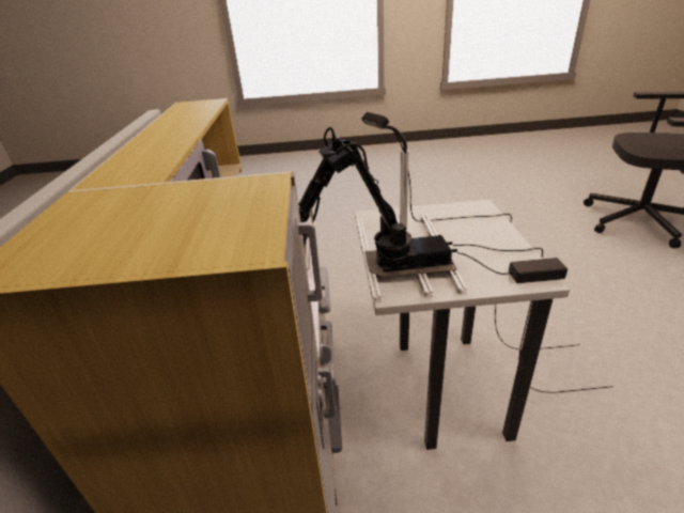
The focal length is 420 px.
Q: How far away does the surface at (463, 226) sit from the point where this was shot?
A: The estimated depth of the surface at (463, 226) from the camera is 1.34 m.
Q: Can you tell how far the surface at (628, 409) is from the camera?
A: The camera sees the surface at (628, 409) at a depth of 1.48 m.
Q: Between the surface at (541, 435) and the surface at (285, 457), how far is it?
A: Measured in 3D, the distance from the surface at (285, 457) to the surface at (541, 435) is 1.11 m.
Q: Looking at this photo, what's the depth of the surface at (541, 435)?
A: Seen from the camera, the surface at (541, 435) lies at a depth of 1.41 m.
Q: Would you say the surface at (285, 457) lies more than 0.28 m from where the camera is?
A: Yes
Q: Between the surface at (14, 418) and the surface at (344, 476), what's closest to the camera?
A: The surface at (14, 418) and the surface at (344, 476) differ in depth, and the closer of them is the surface at (14, 418).
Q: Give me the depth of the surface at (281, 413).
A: The camera sees the surface at (281, 413) at a depth of 0.60 m.
